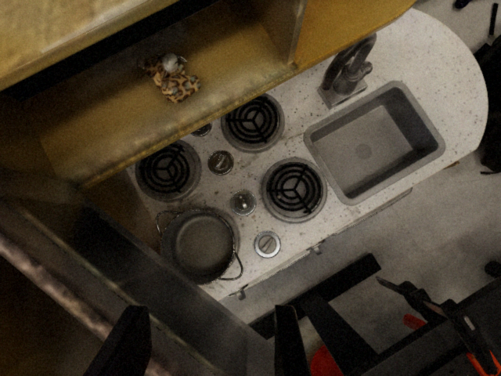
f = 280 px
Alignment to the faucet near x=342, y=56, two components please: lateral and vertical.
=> I'd say 147mm right and 159mm up.
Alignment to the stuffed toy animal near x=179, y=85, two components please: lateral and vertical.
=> I'd say 66mm left and 106mm up.
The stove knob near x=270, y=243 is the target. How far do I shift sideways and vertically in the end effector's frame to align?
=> It's 51mm right and 160mm down in the gripper's frame.
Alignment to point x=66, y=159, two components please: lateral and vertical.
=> I'd say 204mm left and 24mm up.
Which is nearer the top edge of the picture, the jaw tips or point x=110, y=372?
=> The jaw tips are closer to the top edge than point x=110, y=372.
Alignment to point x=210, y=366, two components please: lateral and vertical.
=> I'd say 12mm left and 79mm down.
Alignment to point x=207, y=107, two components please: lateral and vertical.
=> I'd say 38mm left and 83mm up.
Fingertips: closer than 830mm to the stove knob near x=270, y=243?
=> yes
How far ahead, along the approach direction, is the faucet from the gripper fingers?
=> 355mm from the fingertips.
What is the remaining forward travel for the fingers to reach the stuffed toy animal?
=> It's 244mm.
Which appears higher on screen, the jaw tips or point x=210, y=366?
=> In the image, the jaw tips appear higher than point x=210, y=366.
